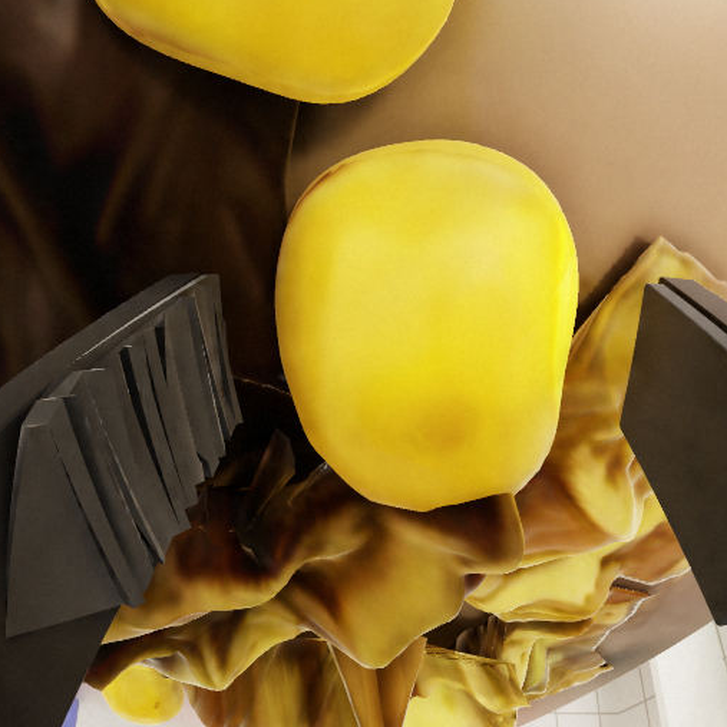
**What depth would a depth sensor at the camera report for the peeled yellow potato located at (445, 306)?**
Approx. 0.068 m.

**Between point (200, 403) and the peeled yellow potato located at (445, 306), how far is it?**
Approx. 0.039 m.

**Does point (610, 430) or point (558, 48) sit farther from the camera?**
Point (610, 430).

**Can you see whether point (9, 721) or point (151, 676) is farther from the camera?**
Point (151, 676).

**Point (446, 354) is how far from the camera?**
Approx. 0.070 m.

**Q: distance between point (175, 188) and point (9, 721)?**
Approx. 0.081 m.

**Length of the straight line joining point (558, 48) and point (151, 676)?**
Approx. 0.336 m.

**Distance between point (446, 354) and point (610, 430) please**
Approx. 0.055 m.

